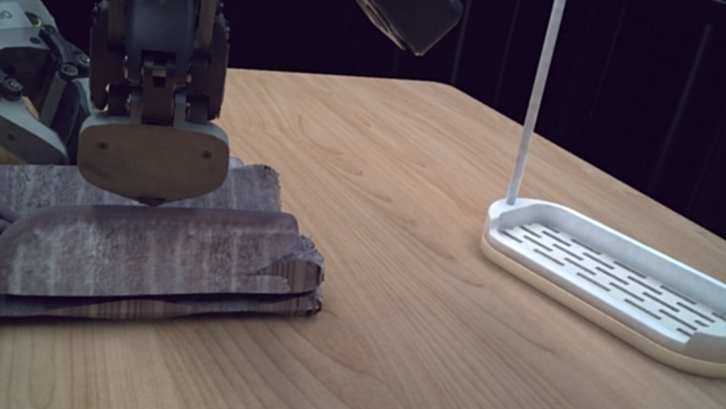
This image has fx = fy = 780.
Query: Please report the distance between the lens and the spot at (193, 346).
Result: About 32.9 cm.
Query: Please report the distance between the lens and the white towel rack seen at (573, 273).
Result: About 43.3 cm.
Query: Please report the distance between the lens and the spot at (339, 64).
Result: About 178.3 cm.
